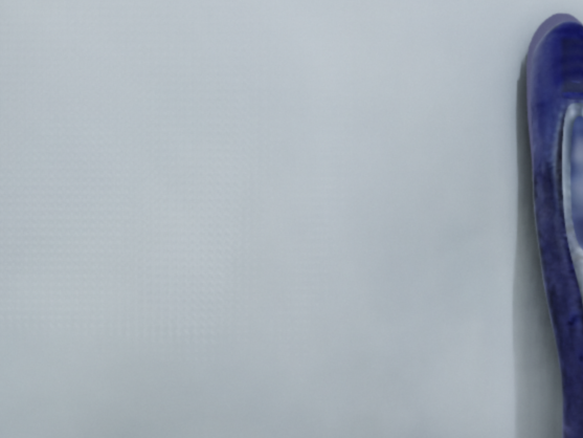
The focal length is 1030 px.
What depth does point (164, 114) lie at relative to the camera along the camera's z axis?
202 mm

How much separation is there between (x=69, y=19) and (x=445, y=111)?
75 millimetres

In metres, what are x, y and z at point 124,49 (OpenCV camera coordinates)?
(-0.031, -0.032, 0.201)

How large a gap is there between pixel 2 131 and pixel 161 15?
37mm

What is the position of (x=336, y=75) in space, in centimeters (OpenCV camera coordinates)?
(0.9, -2.9, 20.9)

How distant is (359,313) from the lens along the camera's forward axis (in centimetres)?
20.4

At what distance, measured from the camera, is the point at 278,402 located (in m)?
0.20

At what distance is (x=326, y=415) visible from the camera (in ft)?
0.66

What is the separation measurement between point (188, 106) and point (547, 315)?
0.08 meters

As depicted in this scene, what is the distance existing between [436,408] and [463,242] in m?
0.03

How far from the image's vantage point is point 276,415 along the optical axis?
0.20 meters

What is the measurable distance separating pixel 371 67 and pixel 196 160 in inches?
1.59

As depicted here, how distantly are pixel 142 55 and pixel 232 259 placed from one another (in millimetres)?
42

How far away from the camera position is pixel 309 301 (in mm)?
203

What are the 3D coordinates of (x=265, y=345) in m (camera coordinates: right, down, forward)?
(-0.005, 0.025, 0.200)

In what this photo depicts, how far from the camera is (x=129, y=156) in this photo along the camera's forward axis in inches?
7.85

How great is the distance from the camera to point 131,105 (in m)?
0.20

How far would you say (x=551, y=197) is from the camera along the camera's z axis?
0.653 ft
